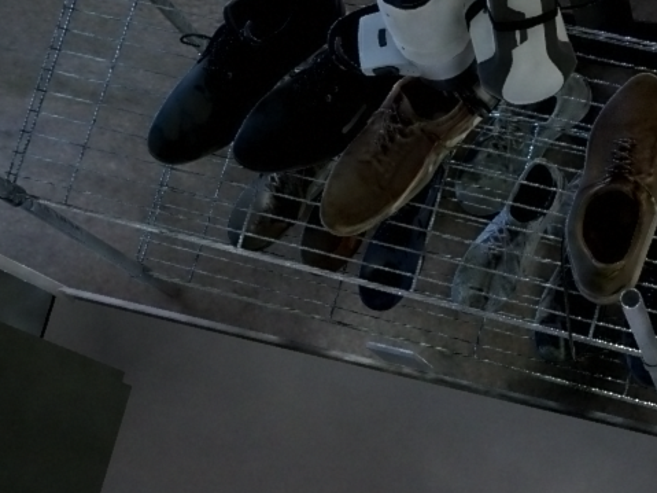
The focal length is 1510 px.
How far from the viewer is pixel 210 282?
2626 mm

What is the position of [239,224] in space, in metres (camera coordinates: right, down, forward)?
(-0.137, -0.033, 2.414)

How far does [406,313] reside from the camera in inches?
98.96

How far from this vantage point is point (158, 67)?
275.5 centimetres

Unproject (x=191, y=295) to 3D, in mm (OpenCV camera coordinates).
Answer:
(-230, 85, 2630)

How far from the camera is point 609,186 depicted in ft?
5.79

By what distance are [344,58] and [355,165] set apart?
0.13m

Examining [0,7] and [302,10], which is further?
[0,7]

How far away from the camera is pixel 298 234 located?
2603 millimetres

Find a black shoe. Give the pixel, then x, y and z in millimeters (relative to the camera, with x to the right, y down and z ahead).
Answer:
(279, 8), at (-62, -308, 2015)

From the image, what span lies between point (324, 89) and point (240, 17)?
162 millimetres

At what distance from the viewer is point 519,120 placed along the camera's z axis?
239.9 cm

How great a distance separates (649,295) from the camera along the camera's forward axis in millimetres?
2157

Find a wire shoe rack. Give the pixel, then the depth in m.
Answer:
(654, 365), 1.793 m

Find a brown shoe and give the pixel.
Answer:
[380,177]

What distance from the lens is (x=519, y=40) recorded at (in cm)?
146.1

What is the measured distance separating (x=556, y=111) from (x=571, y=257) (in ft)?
2.19

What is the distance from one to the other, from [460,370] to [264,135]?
0.69 m
